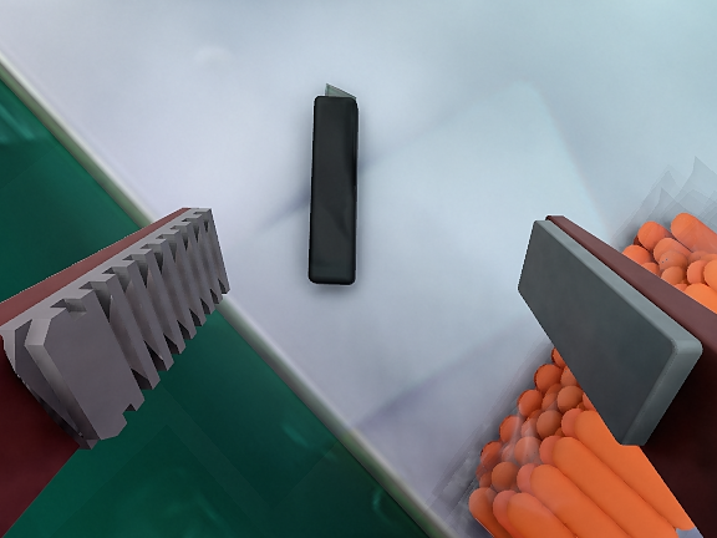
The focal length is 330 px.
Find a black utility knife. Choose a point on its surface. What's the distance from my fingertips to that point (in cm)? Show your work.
Where the fingertips would meet: at (374, 252), depth ≈ 7.6 cm
Black utility knife: at (335, 237), depth ≈ 16.7 cm
Forward = object depth - fingertip depth = 16.7 - 7.6 = 9.1 cm
Right of the fingertips ≈ -2.3 cm
Down from the fingertips ≈ -1.2 cm
Distance = √(forward² + right² + down²) = √(9.1² + (-2.3)² + (-1.2)²) = 9.5 cm
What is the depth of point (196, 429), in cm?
16.3
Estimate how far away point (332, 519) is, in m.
0.158
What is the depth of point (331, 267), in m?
0.165
